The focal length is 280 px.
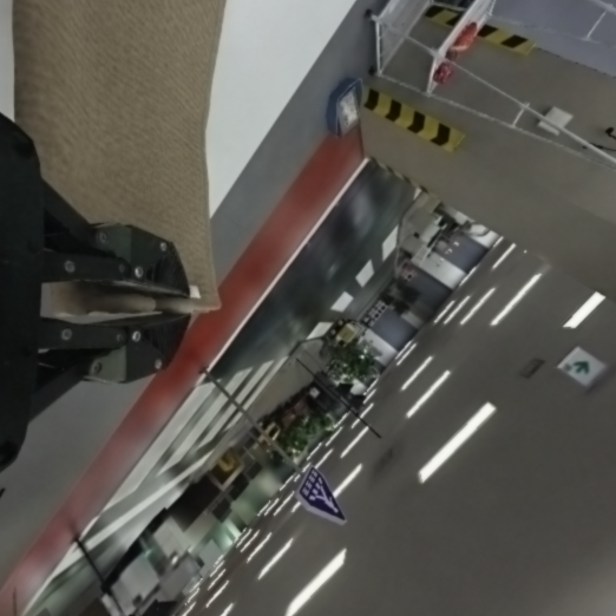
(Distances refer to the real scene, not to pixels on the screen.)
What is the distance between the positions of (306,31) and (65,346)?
1.873 ft

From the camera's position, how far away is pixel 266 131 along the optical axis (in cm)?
50.2

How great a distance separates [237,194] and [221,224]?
0.716 feet

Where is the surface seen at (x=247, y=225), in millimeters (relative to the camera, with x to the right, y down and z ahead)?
(-463, -598, 2000)

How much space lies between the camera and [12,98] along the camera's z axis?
23.8cm

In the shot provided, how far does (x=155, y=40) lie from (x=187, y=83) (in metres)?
0.038

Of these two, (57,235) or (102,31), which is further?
(102,31)

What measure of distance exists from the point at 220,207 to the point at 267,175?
15.72 inches

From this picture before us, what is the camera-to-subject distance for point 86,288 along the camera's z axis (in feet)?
0.432

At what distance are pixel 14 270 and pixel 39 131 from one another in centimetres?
13.3

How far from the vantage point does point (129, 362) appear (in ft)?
0.392

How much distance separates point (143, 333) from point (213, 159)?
420mm

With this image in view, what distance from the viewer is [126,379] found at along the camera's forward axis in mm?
118

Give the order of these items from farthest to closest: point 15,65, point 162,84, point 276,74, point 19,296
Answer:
point 276,74
point 162,84
point 15,65
point 19,296

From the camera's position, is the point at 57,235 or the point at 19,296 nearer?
the point at 19,296

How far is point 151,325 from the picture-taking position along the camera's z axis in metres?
0.135

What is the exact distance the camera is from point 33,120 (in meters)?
0.133

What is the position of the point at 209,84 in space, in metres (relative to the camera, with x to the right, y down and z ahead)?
(-0.107, -0.236, 0.287)

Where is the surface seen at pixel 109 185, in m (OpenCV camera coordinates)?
(-0.134, -0.082, 0.179)

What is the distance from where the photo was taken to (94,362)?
10.0cm

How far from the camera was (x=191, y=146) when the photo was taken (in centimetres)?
26.6

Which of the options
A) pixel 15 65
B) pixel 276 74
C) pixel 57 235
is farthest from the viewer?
pixel 276 74
